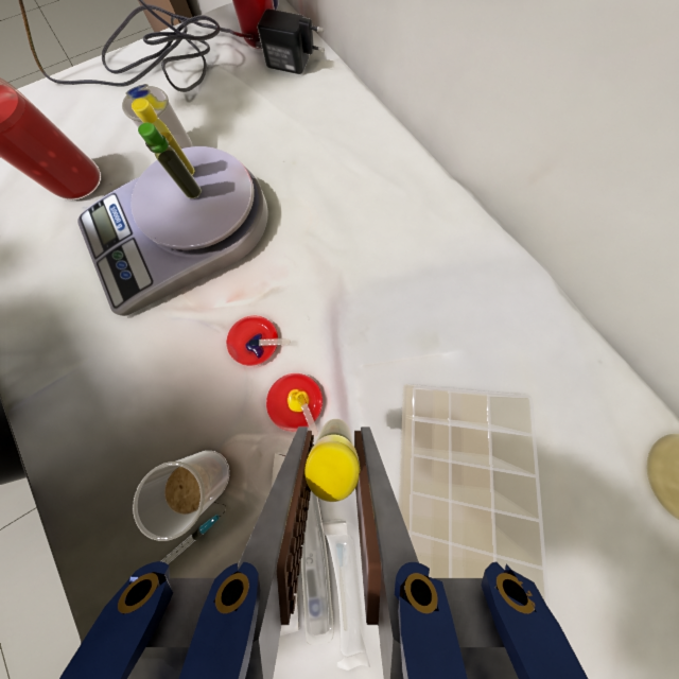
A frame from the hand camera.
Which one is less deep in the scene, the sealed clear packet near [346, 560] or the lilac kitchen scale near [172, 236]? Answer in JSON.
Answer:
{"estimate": "sealed clear packet"}
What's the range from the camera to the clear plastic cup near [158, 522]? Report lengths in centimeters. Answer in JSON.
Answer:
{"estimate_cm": 19.0}
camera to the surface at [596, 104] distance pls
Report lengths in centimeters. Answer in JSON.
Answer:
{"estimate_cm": 18.1}
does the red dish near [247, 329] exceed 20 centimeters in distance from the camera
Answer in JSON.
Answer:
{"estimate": true}
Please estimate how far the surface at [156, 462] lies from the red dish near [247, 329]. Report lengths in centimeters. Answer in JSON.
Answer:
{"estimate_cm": 16.9}
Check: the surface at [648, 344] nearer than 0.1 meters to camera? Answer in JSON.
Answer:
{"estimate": false}
